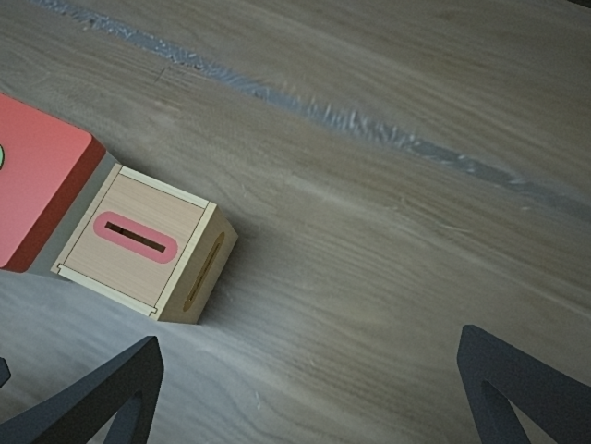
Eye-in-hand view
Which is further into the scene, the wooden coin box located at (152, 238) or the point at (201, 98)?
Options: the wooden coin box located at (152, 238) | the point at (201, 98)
the point at (201, 98)
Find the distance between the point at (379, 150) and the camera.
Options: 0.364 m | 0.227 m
0.364 m
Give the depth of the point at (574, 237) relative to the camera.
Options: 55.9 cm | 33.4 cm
33.4 cm
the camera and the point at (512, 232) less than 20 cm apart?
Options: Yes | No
No
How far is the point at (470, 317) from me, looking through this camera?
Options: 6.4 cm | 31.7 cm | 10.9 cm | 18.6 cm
31.7 cm
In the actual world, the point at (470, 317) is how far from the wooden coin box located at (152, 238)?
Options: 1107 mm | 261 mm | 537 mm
261 mm
